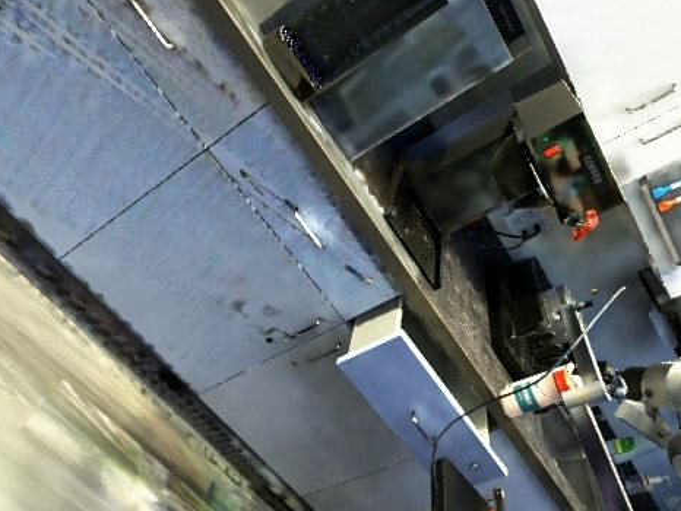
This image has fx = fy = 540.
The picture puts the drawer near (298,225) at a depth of 4 ft.
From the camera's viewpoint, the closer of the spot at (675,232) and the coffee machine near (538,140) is the coffee machine near (538,140).
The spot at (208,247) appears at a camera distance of 4 ft.
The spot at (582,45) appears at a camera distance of 4 ft.
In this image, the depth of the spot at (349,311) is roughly 4 ft.
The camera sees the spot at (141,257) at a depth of 4 ft.
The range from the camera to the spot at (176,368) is 5 ft.
